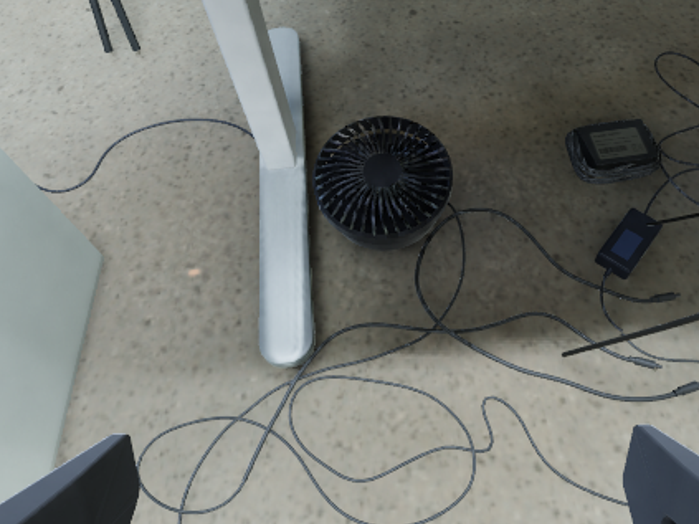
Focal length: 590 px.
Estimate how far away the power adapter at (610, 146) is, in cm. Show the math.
Real span: about 11.0 cm
Edge pixels: (581, 150), (650, 141)
Apparent span = sqrt((650 - 581)^2 + (150 - 141)^2) = 70 px
Depth = focal length * real span / apparent span = 590 * 11.0 / 70 = 92.7 cm
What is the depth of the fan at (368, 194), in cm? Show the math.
Real span: about 20.9 cm
Edge pixels: (335, 228), (431, 132)
Apparent span = sqrt((431 - 335)^2 + (228 - 132)^2) = 136 px
Depth = focal length * real span / apparent span = 590 * 20.9 / 136 = 90.7 cm
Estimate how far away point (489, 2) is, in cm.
119.8
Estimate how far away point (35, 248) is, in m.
0.737
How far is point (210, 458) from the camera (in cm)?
73.7
